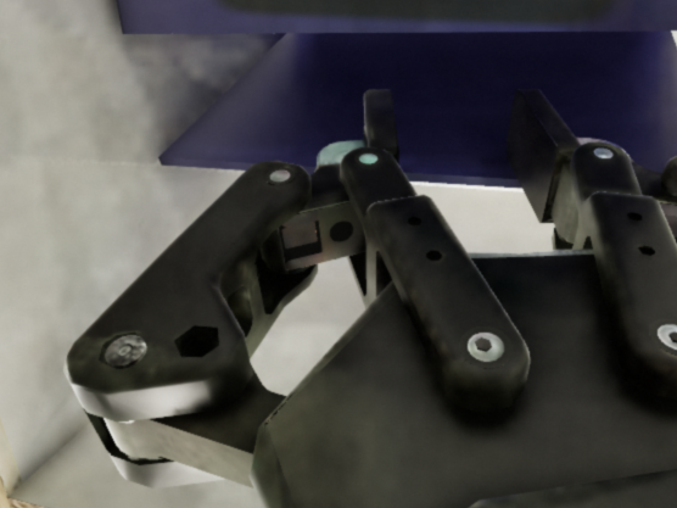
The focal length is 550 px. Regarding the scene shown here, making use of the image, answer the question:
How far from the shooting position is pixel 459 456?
65 mm

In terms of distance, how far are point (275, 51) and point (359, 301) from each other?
123 millimetres

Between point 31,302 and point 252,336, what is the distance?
0.276 feet

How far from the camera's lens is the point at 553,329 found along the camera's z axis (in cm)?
7.9

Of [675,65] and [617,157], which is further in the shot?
[675,65]

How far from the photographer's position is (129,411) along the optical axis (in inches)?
3.00

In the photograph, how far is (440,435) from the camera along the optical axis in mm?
67

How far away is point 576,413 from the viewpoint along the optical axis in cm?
6.8

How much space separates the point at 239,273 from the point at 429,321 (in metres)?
0.037

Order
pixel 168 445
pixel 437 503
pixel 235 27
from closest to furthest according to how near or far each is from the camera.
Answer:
1. pixel 437 503
2. pixel 168 445
3. pixel 235 27

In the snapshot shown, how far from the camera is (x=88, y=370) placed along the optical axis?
7.5 cm

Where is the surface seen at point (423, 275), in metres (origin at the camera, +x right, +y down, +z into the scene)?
(0.013, 0.003, 0.079)

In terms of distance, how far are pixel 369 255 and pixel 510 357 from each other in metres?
0.040

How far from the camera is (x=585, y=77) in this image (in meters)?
0.195

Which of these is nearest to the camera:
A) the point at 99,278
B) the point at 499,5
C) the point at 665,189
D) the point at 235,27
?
the point at 665,189

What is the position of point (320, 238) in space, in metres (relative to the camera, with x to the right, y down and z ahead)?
(-0.003, -0.004, 0.116)

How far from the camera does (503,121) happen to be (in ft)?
0.587

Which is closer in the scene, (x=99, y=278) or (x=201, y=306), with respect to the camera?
(x=201, y=306)

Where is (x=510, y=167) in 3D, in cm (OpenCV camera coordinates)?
(5.2, -2.6, 15.8)

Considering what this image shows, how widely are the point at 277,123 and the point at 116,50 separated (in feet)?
0.184

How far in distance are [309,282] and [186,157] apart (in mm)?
91

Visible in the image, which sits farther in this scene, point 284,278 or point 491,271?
point 284,278

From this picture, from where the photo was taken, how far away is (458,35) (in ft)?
0.793
